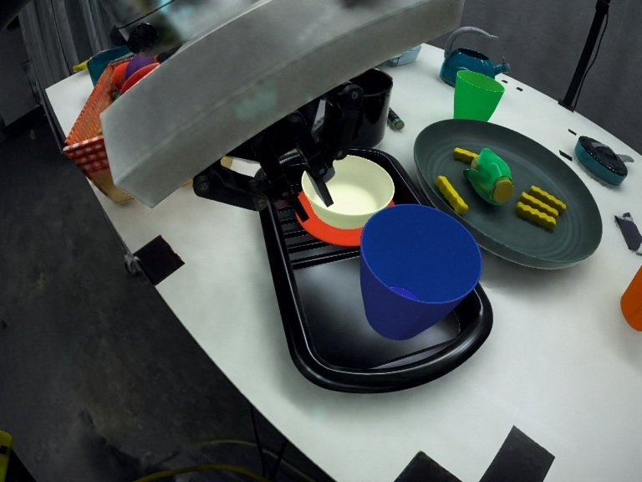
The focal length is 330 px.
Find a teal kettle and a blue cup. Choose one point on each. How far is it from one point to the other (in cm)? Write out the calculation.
Teal kettle: pixel (479, 60), depth ≈ 52.5 cm
Blue cup: pixel (405, 250), depth ≈ 24.1 cm
Offset in the image plane ≈ 43.8 cm
Depth offset = 52.5 − 24.1 = 28.4 cm
Straight-line distance = √(offset in the image plane² + depth offset²) = √(43.8² + 28.4²) = 52.2 cm
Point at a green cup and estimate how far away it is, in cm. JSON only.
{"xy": [476, 97], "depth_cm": 40.0}
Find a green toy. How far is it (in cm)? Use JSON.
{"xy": [500, 192], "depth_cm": 30.0}
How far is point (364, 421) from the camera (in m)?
0.196
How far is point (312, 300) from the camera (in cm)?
25.5
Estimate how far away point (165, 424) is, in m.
0.808
